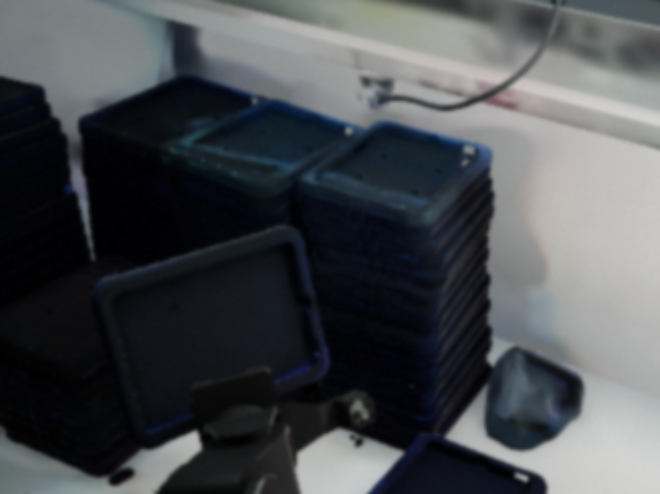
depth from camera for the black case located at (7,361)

1044mm.

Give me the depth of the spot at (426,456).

1044mm.

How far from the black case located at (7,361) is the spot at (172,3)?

416mm.

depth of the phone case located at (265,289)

914mm.

